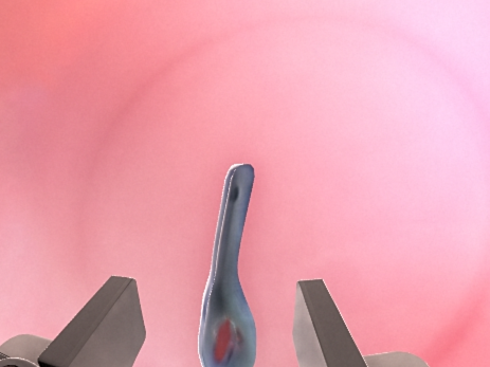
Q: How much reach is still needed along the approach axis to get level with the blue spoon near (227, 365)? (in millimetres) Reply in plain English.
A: The gripper's remaining advance to be level with the blue spoon near (227, 365) is 41 mm.
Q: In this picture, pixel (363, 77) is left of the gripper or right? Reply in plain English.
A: Relative to the gripper, pixel (363, 77) is on the right.
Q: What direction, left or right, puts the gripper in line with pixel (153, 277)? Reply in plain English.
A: Aligning the TCP with pixel (153, 277) requires a shift to the left.
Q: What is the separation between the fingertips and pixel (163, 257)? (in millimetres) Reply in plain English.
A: The Euclidean distance from the gripper fingertips to pixel (163, 257) is 61 mm.
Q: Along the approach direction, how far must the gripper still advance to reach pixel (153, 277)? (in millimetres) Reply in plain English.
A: The gripper's remaining advance to be level with pixel (153, 277) is 53 mm.
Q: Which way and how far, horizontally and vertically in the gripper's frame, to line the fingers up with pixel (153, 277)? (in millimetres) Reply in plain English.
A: The in-plane displacement from the gripper axis to pixel (153, 277) amounts to 35 mm to the left and 20 mm down.
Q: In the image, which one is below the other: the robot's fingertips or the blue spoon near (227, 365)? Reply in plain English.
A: The blue spoon near (227, 365) appears below the robot's fingertips in the image.
